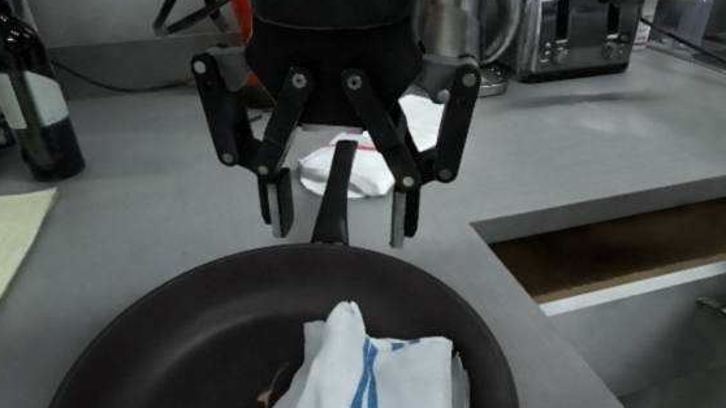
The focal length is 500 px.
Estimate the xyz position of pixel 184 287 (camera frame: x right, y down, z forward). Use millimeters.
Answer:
(-158, 74, 438)

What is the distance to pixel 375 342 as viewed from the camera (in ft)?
1.27

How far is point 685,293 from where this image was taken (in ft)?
1.90

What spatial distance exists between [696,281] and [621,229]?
1.252 feet

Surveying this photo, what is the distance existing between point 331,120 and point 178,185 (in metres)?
0.52

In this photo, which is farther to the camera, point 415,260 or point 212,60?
point 415,260

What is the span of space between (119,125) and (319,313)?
622 millimetres

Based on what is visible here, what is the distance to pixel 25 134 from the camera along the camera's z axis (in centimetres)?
66.6

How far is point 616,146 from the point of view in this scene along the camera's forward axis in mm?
780

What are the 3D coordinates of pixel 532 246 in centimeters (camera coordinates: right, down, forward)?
(30.7, 7.6, 89.9)

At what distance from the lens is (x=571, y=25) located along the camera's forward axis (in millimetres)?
991

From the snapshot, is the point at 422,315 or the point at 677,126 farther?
the point at 677,126

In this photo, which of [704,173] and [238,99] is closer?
[238,99]

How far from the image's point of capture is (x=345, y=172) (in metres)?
0.55

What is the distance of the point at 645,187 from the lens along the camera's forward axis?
670 millimetres

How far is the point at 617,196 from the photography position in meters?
0.66

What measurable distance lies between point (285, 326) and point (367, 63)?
30.4cm
